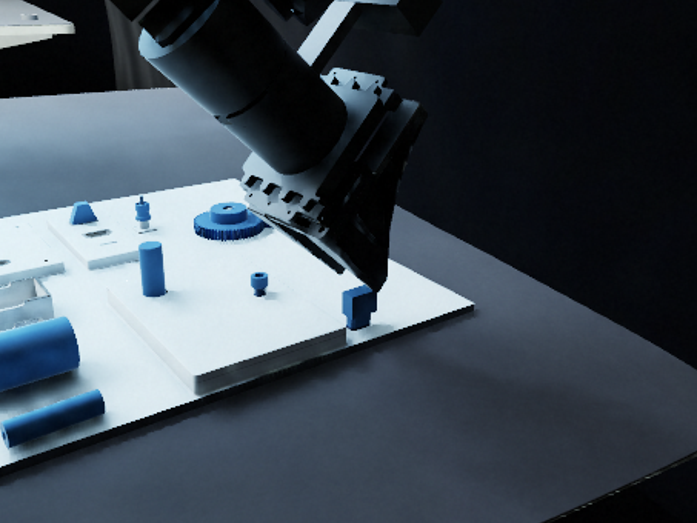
- camera-to-thin blue cylinder near (20,426) distance (cm): 39.8
- the blue rectangular block near (360,311) ↔ the blue peg near (146,273) distance (cm): 14.8
- farther target (the blue rectangular block near (360,311), the spot at pixel (623,414)): blue rectangular block near (360,311)
- distance from camera to the spot at pixel (577,502) (cm): 36.9
